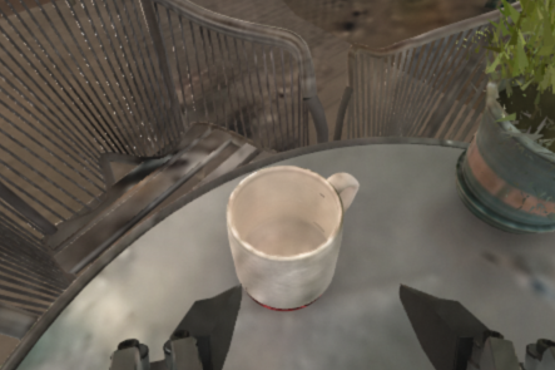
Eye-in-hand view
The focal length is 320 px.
In the wrist view, how should the gripper be shifted to sit in line with the white cup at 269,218? A rough figure will do.
left 4 centimetres, up 0 centimetres

How far are the fingers' ends from point 520,163? A rough figure will do.
23 centimetres

Which way is point 18,324 from the gripper, left or right?
left

wrist camera: gripper needs up or down to point at point 18,324?
down

Determine the left-right offset of point 325,265 from the fingertips. A rough figure will do.
right 1 centimetre

What is the projected distance from the fingertips to the white cup along the approach direction? A rough figure will do.
16 centimetres

